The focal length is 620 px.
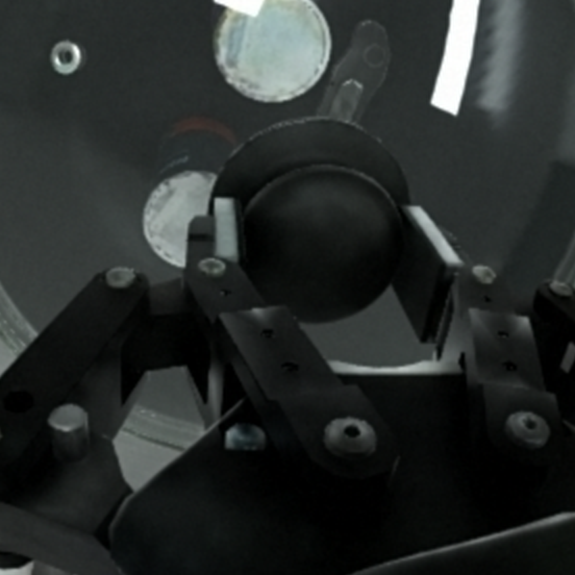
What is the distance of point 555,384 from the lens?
0.133 m

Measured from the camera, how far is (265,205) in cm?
15.1

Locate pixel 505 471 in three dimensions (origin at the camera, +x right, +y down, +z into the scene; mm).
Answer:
(29, 25, 77)

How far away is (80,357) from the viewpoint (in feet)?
0.310

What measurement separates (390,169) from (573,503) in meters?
0.112

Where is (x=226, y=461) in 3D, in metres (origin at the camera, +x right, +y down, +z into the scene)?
(-0.008, 0.024, 0.082)

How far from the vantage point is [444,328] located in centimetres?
13.8

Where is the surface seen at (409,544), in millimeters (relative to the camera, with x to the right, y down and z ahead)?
(16, 32, 73)

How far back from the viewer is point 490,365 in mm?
97

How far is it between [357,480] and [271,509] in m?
0.012

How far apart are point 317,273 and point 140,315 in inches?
2.21

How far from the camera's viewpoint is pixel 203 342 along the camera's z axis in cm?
12.4

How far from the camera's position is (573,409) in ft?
0.399

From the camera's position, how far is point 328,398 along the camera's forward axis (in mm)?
83

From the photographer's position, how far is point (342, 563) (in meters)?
0.069
